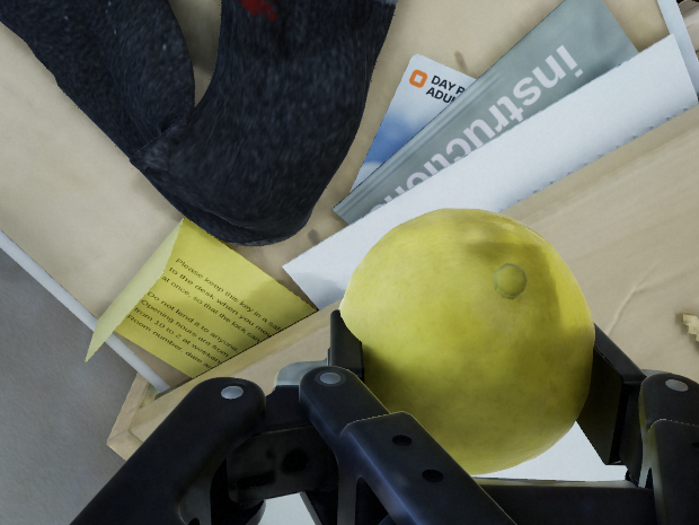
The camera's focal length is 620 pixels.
Tell me the distance from the viewpoint to the grey-green booklet at 536,76.
Answer: Approximately 284 mm.
Tell me the distance from the viewpoint to the yellow paper note at 211,321.
Answer: Approximately 361 mm.
Tell me the distance from the viewpoint to the point at 457,493.
Answer: Approximately 83 mm.
Tell me the distance from the viewpoint to the point at 351,407.
Answer: Approximately 111 mm.
Tell me the distance from the viewpoint to the point at 178,360.
Answer: Approximately 377 mm.
Tell me the distance from the viewpoint to the point at 677,66.
Answer: Approximately 280 mm.
what depth is the point at 208,297 at
Answer: Looks like 352 mm.
What is the distance between the camera and the point at 142,133?
Answer: Approximately 288 mm.
